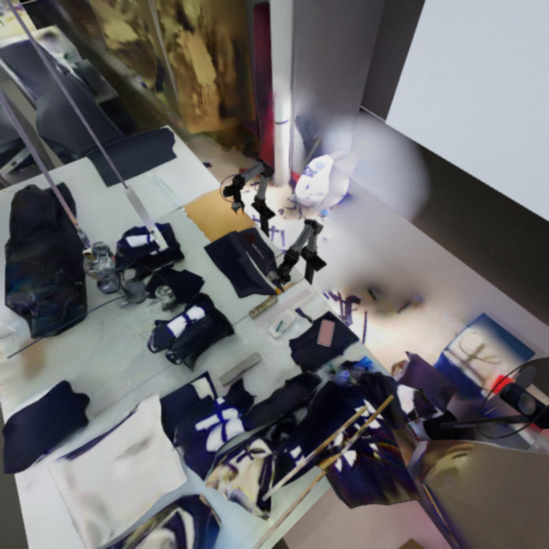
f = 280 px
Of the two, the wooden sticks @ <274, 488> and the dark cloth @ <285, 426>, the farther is the dark cloth.
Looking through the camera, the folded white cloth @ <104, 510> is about 1.33 m away.
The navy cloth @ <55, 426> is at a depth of 1.49 m.
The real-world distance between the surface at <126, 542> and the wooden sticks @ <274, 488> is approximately 0.71 m.
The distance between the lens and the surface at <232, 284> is 2.00 m.
